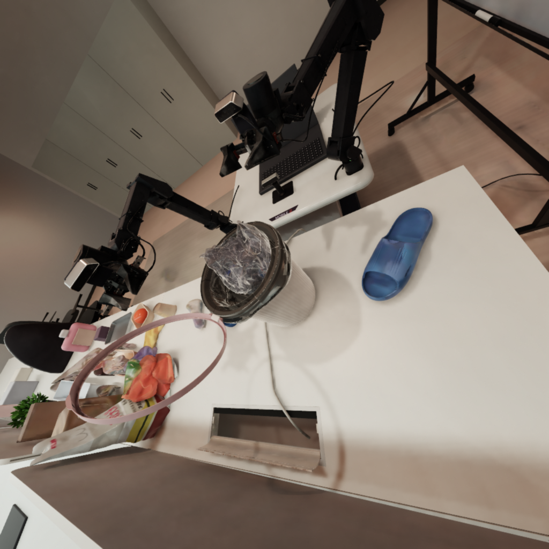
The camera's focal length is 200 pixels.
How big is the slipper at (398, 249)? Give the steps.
Real size ≈ 28.0 cm
Edges: (373, 300), (420, 207)
Size in pixels = √((420 − 373)² + (300 − 207)²) = 104 px
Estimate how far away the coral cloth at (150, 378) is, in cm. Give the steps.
Real size ≈ 13.0 cm
Edges: (139, 373), (169, 388)
Size in pixels = √((169 − 139)² + (388 − 373)²) = 34 px
Depth = focal length × real size ÷ size in pixels = 200 × 13.0 ÷ 34 = 76.5 cm
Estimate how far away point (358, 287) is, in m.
0.563
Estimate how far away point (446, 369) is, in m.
0.402
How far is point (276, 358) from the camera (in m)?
0.617
